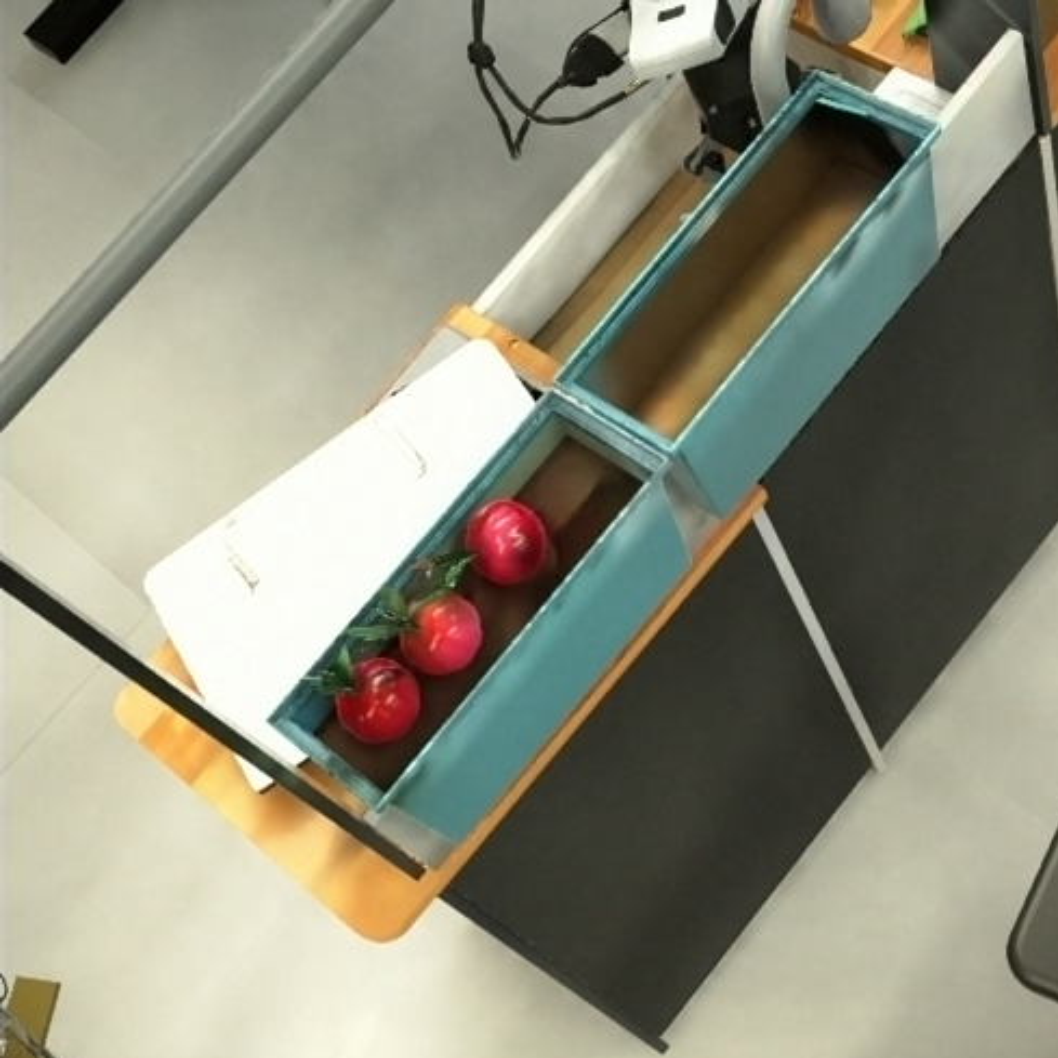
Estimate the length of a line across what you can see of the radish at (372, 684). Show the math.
Real size: about 4.5 cm
Opposite edges: (339, 716), (397, 662)
Apparent size = sqrt((397 - 339)^2 + (716 - 662)^2) = 79 px
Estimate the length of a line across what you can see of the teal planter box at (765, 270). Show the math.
Real size: about 14.3 cm
Opposite edges: (694, 211), (863, 352)
Apparent size = sqrt((863 - 694)^2 + (352 - 211)^2) = 220 px
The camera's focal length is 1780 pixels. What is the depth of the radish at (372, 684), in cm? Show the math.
Distance from the camera = focal length * real size / apparent size = 1780 * 4.5 / 79 = 101.4 cm
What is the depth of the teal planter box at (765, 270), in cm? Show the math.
Distance from the camera = focal length * real size / apparent size = 1780 * 14.3 / 220 = 115.7 cm
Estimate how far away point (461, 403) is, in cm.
123.0
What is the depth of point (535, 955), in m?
1.335
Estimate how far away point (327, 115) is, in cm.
223.0
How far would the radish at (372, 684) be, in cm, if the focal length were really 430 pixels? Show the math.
Distance from the camera = focal length * real size / apparent size = 430 * 4.5 / 79 = 24.5 cm
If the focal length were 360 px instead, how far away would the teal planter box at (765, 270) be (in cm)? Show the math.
Distance from the camera = focal length * real size / apparent size = 360 * 14.3 / 220 = 23.4 cm
